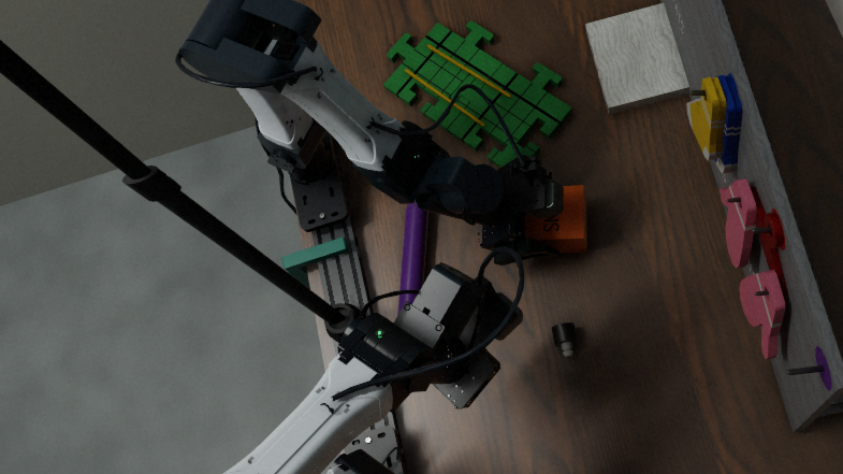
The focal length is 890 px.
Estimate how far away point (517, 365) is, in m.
1.196
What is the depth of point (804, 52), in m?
1.256
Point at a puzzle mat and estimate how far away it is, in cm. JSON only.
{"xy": [525, 108], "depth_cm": 129.5}
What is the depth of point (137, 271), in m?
2.208
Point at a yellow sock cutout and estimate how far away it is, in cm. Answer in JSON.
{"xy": [701, 123], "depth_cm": 102.6}
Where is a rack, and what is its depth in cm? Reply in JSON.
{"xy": [693, 40], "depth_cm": 114.1}
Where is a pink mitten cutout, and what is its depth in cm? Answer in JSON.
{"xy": [769, 304], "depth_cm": 96.0}
